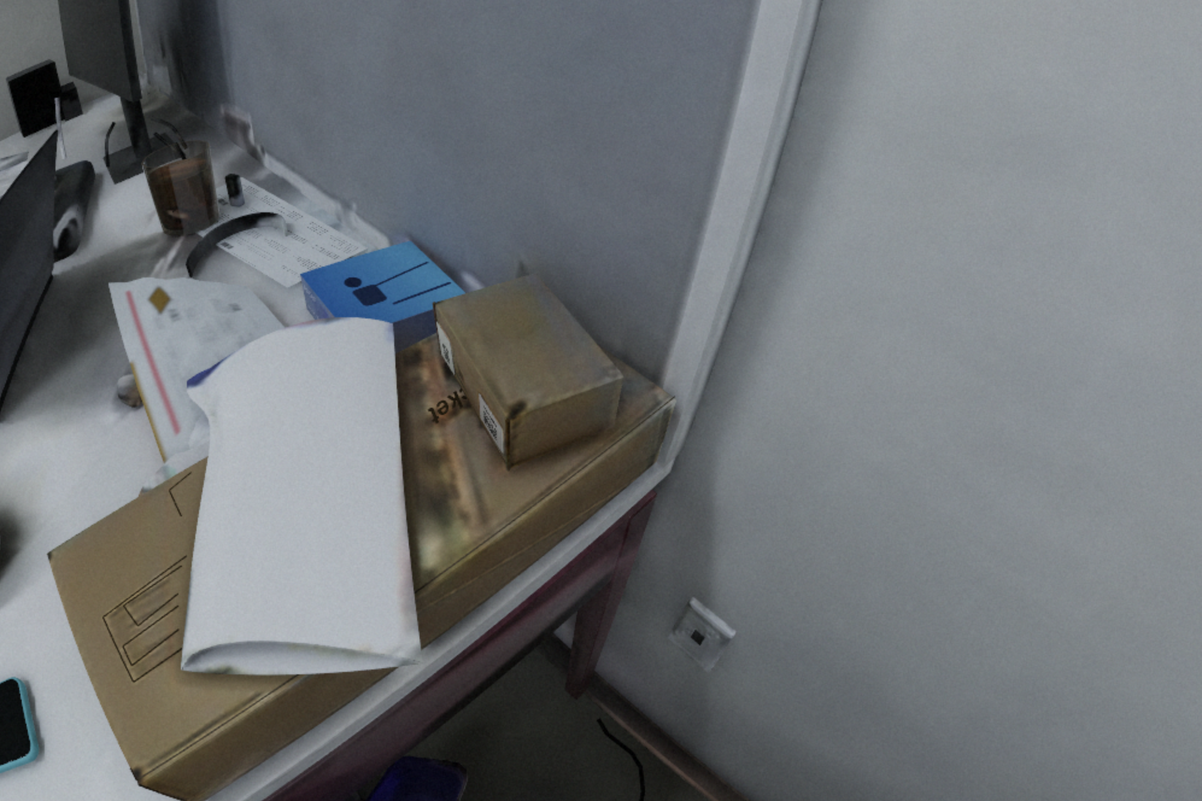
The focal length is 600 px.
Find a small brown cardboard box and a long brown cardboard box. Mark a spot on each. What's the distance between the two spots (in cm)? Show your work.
Small brown cardboard box: pixel (525, 397), depth ≈ 37.7 cm
Long brown cardboard box: pixel (168, 738), depth ≈ 24.2 cm
Difference across the image ≈ 26.5 cm
Depth difference = 37.7 - 24.2 = 13.5 cm
Straight-line distance = √(difference across the image² + depth difference²) = √(26.5² + 13.5²) = 29.7 cm
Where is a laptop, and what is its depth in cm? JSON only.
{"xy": [10, 299], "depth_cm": 47.3}
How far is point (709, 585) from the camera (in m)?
0.63
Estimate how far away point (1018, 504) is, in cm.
32.6
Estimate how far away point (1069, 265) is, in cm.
24.5
